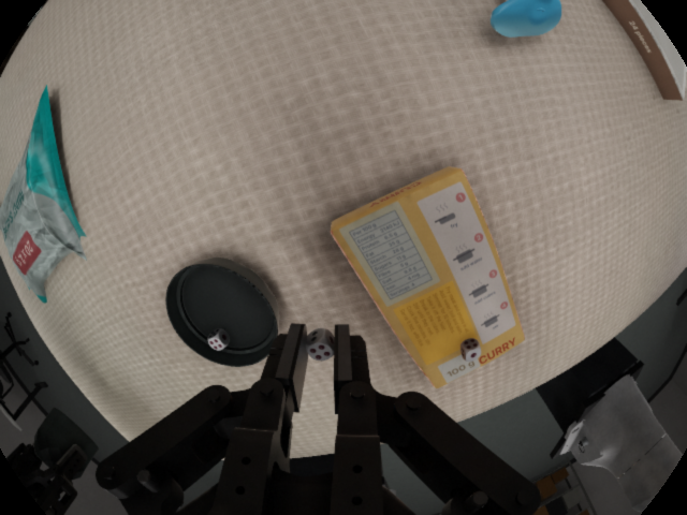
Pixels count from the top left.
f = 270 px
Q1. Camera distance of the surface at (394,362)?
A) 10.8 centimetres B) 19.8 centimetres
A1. B) 19.8 centimetres

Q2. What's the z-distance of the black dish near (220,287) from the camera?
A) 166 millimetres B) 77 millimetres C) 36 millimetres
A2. A) 166 millimetres

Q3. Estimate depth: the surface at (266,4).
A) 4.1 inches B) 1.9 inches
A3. A) 4.1 inches

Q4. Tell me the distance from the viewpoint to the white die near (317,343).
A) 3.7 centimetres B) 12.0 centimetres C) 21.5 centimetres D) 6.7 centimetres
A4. B) 12.0 centimetres

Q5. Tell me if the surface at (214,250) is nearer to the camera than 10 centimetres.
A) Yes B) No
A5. B) No

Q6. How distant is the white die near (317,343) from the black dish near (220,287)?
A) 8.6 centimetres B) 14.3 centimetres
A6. A) 8.6 centimetres

